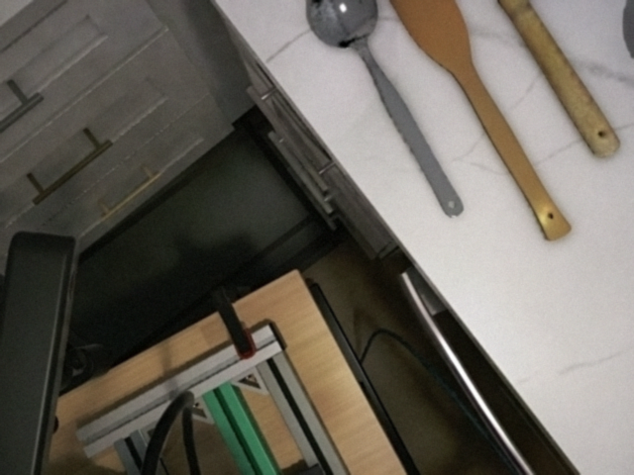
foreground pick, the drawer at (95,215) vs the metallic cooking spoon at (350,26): the metallic cooking spoon
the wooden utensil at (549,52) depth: 57 cm
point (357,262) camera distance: 148 cm
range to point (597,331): 55 cm
